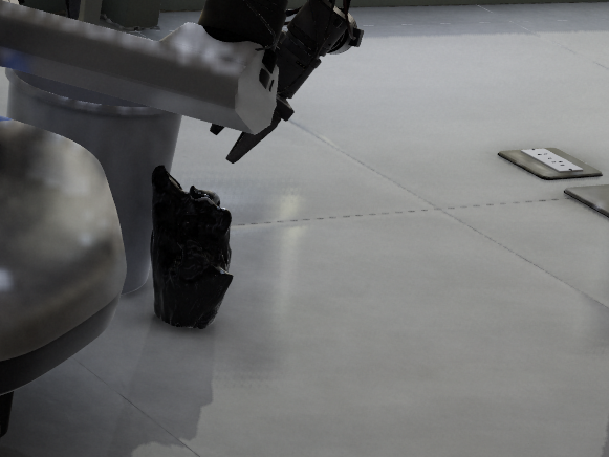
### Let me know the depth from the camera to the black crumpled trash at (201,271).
10.3 feet or so.

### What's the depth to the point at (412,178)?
Maybe 12.7 feet.

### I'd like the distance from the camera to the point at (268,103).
I'd estimate 9.0 feet.

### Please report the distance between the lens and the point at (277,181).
I'd say 12.3 feet.

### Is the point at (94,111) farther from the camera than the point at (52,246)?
Yes

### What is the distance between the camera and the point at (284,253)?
That's 11.4 feet.

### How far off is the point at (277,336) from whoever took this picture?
Estimated at 10.5 feet.

